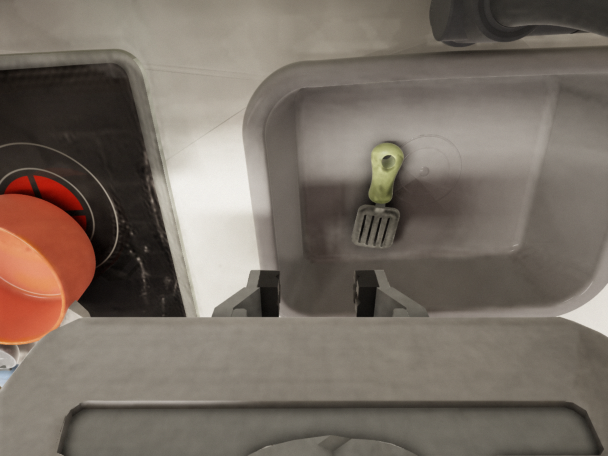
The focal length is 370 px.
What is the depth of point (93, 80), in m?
0.198
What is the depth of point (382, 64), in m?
0.193
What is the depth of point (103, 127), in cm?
20.9
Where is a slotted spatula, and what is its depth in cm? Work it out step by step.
Location: (385, 175)
Edge pixels: (370, 247), (395, 144)
Size in pixels = sqrt((395 - 370)^2 + (247 - 144)^2) = 106 px
Physical size: about 8.5 cm
Depth = focal length * physical size / size in pixels = 370 * 8.5 / 106 = 29.7 cm
